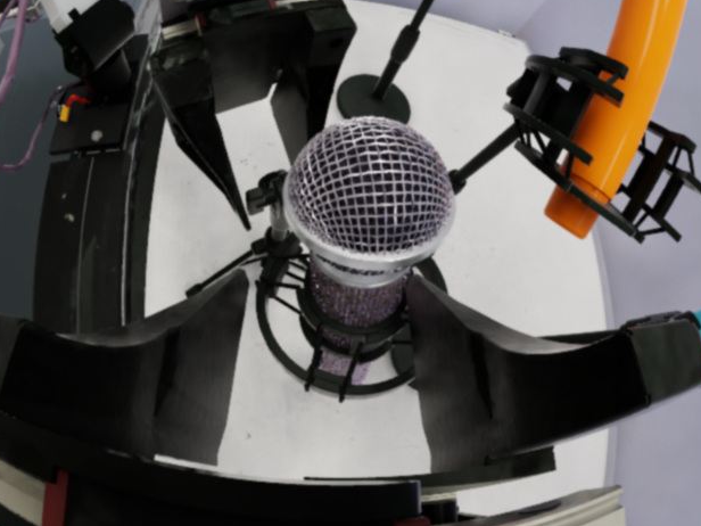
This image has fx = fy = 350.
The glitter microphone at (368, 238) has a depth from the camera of 3.5 in.
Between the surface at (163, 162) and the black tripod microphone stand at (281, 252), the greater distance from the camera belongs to the surface at (163, 162).
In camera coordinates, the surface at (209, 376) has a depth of 3.9 in.
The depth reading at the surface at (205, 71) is 4.4 in.
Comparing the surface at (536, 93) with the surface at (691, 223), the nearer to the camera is the surface at (536, 93).
